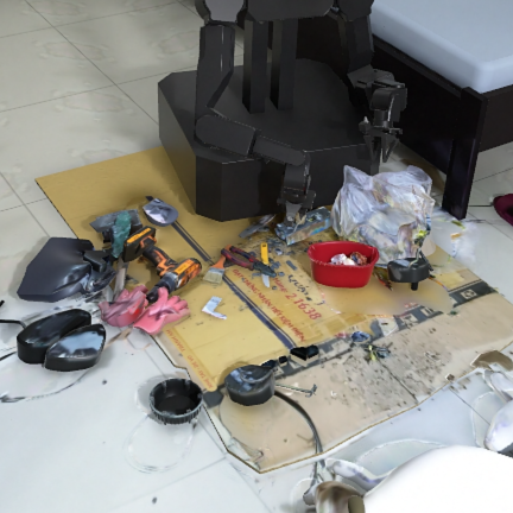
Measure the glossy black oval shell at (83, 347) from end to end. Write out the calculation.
Real span ≈ 15.9 cm
Edge pixels: (45, 360), (105, 340)
Span in the image = √((105 − 45)² + (360 − 340)²) = 63 px
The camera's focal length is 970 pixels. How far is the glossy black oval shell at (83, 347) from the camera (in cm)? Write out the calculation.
Depth = focal length × real span ÷ span in the image = 970 × 15.9 ÷ 63 = 244.8 cm
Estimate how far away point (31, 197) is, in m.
3.079
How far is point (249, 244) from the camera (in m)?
2.925
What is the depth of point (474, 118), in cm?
287.8
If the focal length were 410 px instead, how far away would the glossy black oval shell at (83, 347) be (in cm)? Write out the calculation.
Depth = focal length × real span ÷ span in the image = 410 × 15.9 ÷ 63 = 103.5 cm
